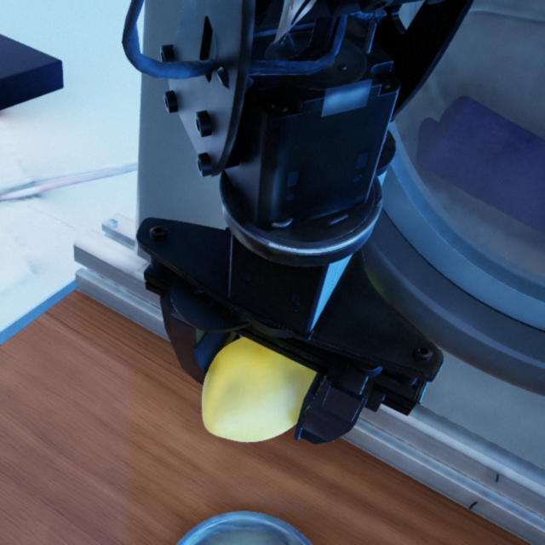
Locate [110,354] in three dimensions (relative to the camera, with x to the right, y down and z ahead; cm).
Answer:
(-9.0, 4.6, 31.5)

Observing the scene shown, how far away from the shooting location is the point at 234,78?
0.092 meters

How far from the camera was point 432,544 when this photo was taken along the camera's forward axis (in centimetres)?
26.5

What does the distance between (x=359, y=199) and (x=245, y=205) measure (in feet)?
0.087

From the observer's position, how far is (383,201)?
0.205 metres

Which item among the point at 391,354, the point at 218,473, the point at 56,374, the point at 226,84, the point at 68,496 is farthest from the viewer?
the point at 56,374

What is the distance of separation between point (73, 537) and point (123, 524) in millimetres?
20

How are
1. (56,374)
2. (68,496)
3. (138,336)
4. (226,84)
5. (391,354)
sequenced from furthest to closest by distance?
(138,336) → (56,374) → (68,496) → (391,354) → (226,84)

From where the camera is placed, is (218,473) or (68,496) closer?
(68,496)

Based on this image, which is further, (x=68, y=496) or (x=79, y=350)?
(x=79, y=350)

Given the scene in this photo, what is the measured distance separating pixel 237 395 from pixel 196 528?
0.063 m

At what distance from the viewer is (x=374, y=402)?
0.583 ft

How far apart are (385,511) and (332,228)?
0.645 ft

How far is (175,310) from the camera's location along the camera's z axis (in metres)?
0.175

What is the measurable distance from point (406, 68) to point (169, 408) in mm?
226

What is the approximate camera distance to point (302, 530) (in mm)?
259

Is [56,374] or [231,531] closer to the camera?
[231,531]

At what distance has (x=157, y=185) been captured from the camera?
0.917 feet

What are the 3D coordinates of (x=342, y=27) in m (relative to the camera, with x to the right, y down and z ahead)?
(0.012, -0.042, 0.098)

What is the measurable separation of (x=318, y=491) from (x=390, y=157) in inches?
7.38

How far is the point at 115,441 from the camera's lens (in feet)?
0.903

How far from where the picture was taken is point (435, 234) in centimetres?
20.3

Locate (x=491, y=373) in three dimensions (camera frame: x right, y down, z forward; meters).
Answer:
(0.082, 0.038, 0.213)
